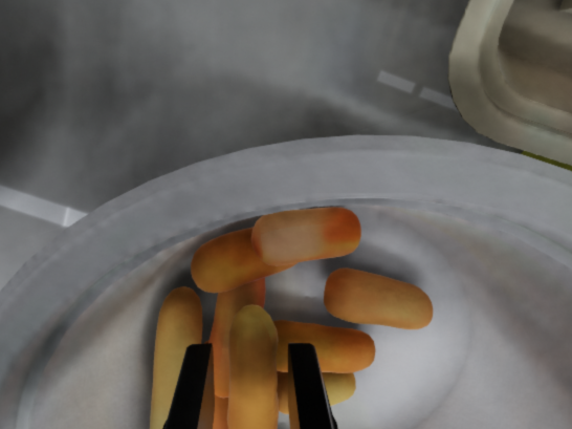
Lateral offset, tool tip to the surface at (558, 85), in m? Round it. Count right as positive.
+0.07

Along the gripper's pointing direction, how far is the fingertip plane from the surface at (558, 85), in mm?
12

